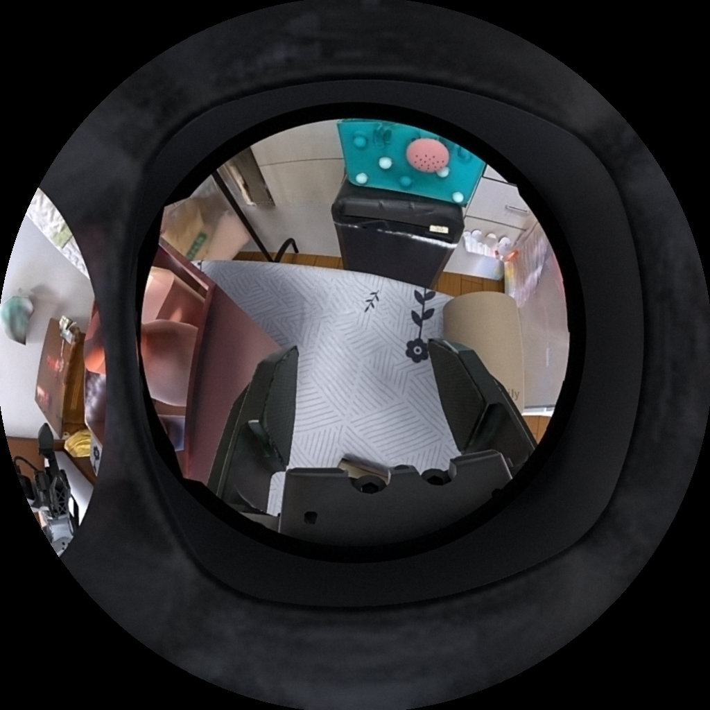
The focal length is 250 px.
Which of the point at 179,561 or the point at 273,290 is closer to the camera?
the point at 179,561

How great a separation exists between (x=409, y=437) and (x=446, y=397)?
0.157 metres

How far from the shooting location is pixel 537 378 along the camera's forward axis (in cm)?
73.7

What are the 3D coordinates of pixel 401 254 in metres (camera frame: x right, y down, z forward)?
(0.127, -0.277, 0.632)

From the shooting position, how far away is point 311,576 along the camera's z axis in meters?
0.012

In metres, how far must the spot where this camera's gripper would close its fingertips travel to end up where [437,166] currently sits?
0.468

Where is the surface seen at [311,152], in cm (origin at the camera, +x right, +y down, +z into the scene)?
(-13.2, -61.6, 56.9)

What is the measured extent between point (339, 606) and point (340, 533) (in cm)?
1.2

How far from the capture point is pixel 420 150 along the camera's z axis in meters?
0.336

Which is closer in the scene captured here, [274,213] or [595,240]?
[595,240]

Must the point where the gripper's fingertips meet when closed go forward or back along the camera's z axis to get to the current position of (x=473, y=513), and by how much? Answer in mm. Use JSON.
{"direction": "back", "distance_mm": 100}

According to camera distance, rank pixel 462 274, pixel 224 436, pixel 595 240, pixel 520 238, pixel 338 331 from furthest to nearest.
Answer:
pixel 462 274 > pixel 520 238 > pixel 338 331 > pixel 224 436 > pixel 595 240

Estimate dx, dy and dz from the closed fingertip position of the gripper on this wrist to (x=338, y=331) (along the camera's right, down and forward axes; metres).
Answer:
(-0.022, -0.022, 0.147)

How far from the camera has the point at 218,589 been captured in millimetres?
12

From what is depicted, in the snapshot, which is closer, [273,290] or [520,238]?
[273,290]

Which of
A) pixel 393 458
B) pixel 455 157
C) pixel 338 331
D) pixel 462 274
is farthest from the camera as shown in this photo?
pixel 462 274

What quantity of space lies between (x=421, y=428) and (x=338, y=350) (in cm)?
11.6

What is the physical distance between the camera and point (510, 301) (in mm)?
182

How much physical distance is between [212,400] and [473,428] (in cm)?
13.1

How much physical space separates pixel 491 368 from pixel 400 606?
0.619 feet

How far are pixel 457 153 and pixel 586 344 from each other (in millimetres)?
551

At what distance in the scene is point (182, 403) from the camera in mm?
132

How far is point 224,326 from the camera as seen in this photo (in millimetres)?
117

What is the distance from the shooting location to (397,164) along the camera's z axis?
414mm

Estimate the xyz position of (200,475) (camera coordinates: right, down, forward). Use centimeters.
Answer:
(-9.9, 7.7, 12.3)

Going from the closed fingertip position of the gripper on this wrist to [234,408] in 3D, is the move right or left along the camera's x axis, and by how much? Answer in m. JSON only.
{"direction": "left", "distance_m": 0.043}

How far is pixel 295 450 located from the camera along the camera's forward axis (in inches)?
9.19
